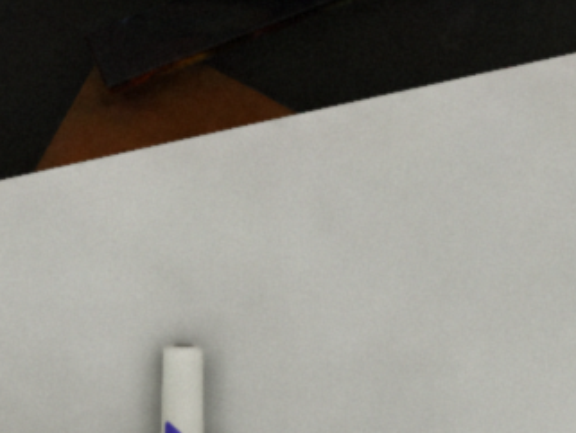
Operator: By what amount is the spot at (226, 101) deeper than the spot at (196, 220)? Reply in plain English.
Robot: About 25.9 in further away.
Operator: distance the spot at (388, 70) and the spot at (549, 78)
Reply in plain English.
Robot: Around 27.9 in, point to point.
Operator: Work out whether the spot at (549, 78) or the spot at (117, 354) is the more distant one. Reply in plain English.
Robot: The spot at (549, 78) is the more distant one.
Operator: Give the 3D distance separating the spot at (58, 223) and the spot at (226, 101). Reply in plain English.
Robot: Somewhere around 26.9 in.
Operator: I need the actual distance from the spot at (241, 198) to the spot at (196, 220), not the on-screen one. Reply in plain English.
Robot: Just about 0.5 in.
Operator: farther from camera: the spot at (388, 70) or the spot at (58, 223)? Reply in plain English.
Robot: Probably the spot at (388, 70).
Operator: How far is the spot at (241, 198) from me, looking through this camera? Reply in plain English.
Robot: The spot at (241, 198) sits about 5.8 in away.
